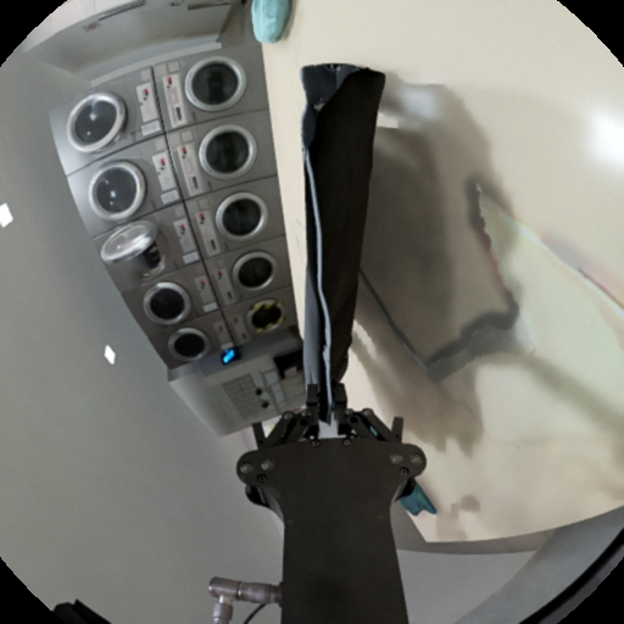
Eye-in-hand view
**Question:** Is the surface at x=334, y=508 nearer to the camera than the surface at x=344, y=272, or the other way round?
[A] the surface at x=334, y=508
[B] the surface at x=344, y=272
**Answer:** A

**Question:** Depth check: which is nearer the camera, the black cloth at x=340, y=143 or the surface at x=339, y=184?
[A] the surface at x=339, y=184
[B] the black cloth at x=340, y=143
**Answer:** B

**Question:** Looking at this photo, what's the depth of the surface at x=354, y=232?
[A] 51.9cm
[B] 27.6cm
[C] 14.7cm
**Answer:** B

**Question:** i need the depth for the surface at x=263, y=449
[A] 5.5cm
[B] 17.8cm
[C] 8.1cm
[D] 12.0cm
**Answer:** D

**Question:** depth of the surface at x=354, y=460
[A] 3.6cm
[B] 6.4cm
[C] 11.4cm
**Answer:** C

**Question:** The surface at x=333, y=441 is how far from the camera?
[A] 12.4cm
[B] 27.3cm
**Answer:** A

